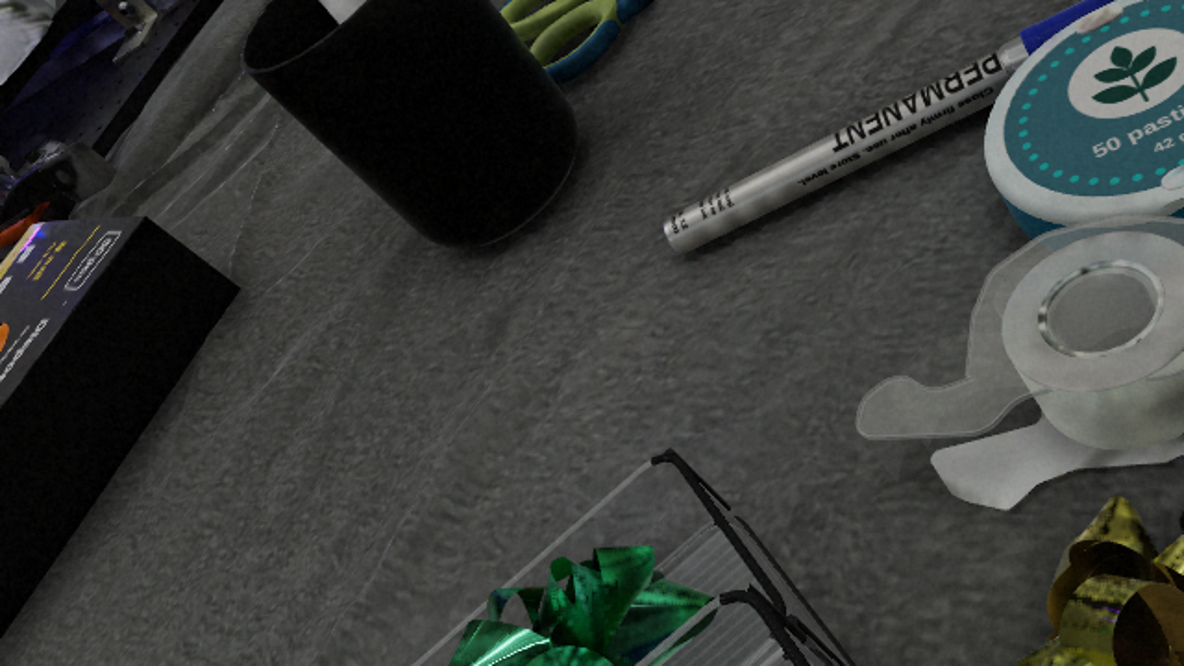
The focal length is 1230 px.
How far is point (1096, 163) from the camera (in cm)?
28.9
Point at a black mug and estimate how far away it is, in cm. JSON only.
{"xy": [419, 134], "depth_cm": 42.0}
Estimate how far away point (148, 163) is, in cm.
74.2
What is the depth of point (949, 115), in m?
0.350
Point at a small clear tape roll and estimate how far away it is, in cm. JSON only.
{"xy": [1070, 289], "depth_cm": 26.9}
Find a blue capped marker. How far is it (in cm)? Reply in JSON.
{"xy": [905, 117], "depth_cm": 35.3}
